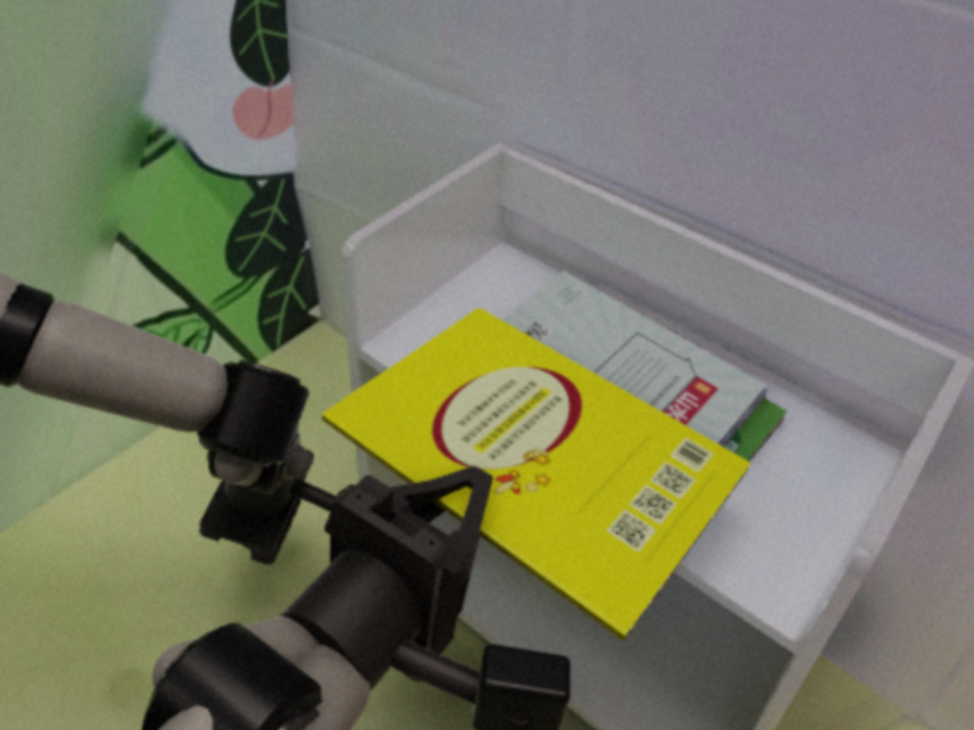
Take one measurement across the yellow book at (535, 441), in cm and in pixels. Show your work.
Actual span ≈ 22.2 cm
Edges: (413, 351), (687, 553)
Span in pixels = sqrt((687 - 413)^2 + (553 - 351)^2) = 340 px
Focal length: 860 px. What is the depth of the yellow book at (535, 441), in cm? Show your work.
Distance from the camera = focal length * actual span / span in pixels = 860 * 22.2 / 340 = 56.2 cm
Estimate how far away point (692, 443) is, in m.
0.558
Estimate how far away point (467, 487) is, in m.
0.506
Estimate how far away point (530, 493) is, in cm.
50.8
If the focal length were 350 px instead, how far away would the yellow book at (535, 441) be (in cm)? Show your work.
Distance from the camera = focal length * actual span / span in pixels = 350 * 22.2 / 340 = 22.9 cm
